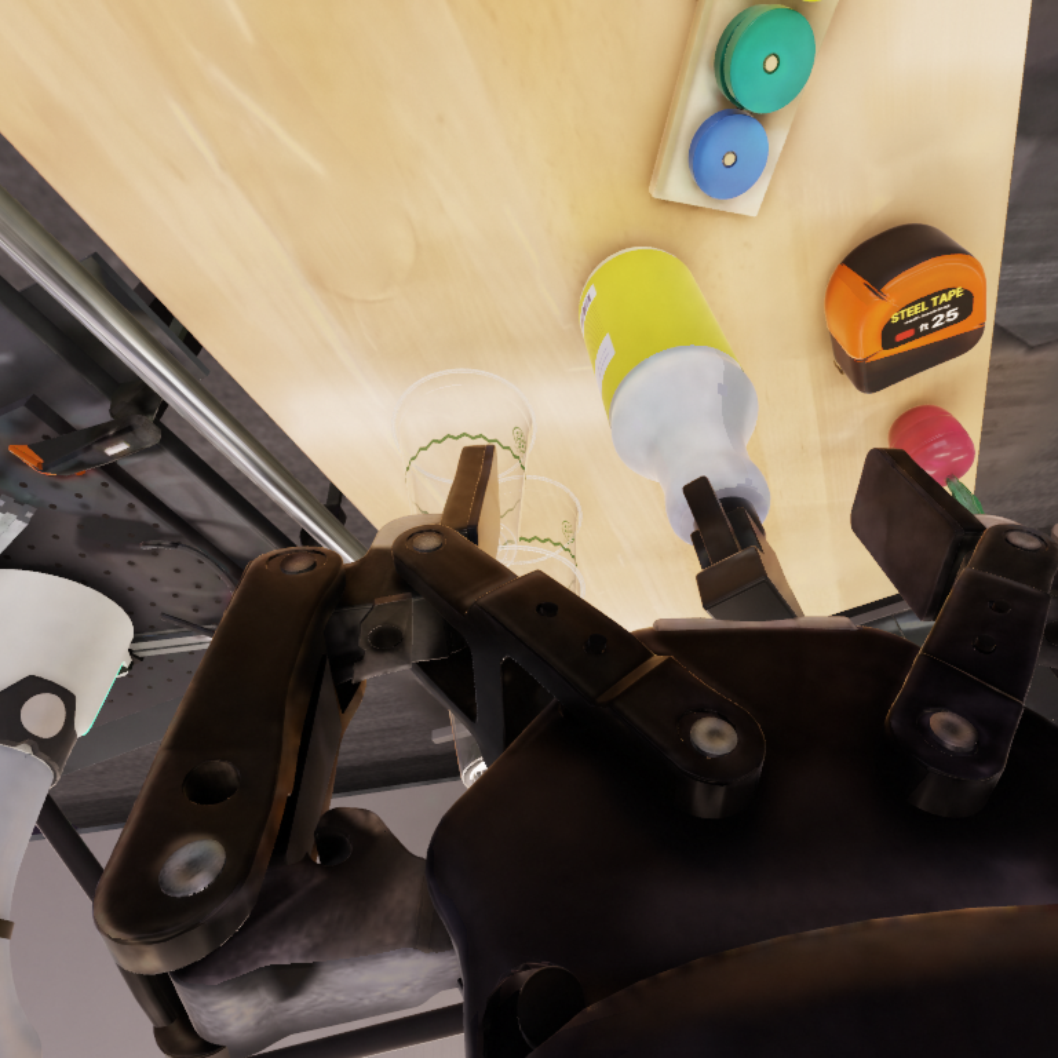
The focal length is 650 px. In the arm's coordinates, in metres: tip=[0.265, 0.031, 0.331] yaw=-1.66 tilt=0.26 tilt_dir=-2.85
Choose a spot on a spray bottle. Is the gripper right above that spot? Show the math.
Spray bottle: at (666, 327)
Where the gripper would land: (562, 162)
Offset right in the picture ≈ 0.037 m
Offset up in the picture ≈ -0.040 m
Picture right, in the arm's axes = (cos(yaw), sin(yaw)) = (cos(-1.66), sin(-1.66)) = (-0.089, -0.996)
Picture up, in the arm's axes = (-sin(yaw), cos(yaw)) = (0.996, -0.089)
Move = offset right × picture right + offset up × picture up = 0.037 × (-0.089, -0.996) + (-0.040) × (0.996, -0.089) = (-0.043, -0.033) m
Target = tip + move = (0.265, 0.031) + (-0.043, -0.033) = (0.222, -0.002) m
Distance to move = √((-0.043)² + (-0.033)²) = 0.054 m
Lined up (within 0.02 m)? 0.054 ≥ 0.02, so no
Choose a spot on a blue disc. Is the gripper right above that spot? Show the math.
Blue disc: at (732, 181)
Where the gripper would land: (562, 162)
Offset right in the picture ≈ 0.082 m
Offset up in the picture ≈ -0.002 m
Picture right, in the arm's axes = (cos(yaw), sin(yaw)) = (cos(-1.66), sin(-1.66)) = (-0.089, -0.996)
Picture up, in the arm's axes = (-sin(yaw), cos(yaw)) = (0.996, -0.089)
Move = offset right × picture right + offset up × picture up = 0.082 × (-0.089, -0.996) + (-0.002) × (0.996, -0.089) = (-0.009, -0.081) m
Target = tip + move = (0.265, 0.031) + (-0.009, -0.081) = (0.256, -0.050) m
Distance to move = √((-0.009)² + (-0.081)²) = 0.081 m
Lined up (within 0.02 m)? 0.081 ≥ 0.02, so no
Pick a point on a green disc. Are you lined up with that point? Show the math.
Green disc: at (740, 61)
Where the gripper would land: (562, 162)
Offset right in the picture ≈ 0.072 m
Offset up in the picture ≈ 0.049 m
Picture right, in the arm's axes = (cos(yaw), sin(yaw)) = (cos(-1.66), sin(-1.66)) = (-0.089, -0.996)
Picture up, in the arm's axes = (-sin(yaw), cos(yaw)) = (0.996, -0.089)
Move = offset right × picture right + offset up × picture up = 0.072 × (-0.089, -0.996) + 0.049 × (0.996, -0.089) = (0.042, -0.076) m
Target = tip + move = (0.265, 0.031) + (0.042, -0.076) = (0.307, -0.045) m
Distance to move = √(0.042² + (-0.076)²) = 0.087 m
Lined up (within 0.02 m)? 0.087 ≥ 0.02, so no
